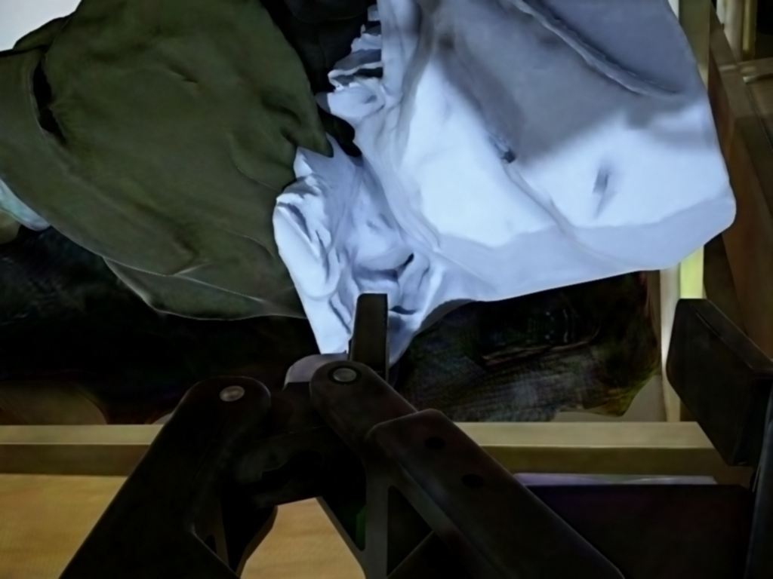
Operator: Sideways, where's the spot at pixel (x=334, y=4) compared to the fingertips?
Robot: left 6.8 centimeters
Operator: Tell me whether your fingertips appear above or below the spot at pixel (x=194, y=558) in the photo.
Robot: above
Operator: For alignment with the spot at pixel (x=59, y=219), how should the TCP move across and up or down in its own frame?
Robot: left 22.8 centimeters, down 4.3 centimeters
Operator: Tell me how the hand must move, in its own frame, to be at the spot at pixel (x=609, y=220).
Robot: right 6.2 centimeters, down 1.6 centimeters, forward 13.8 centimeters
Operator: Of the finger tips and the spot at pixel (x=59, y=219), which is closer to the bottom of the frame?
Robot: the finger tips
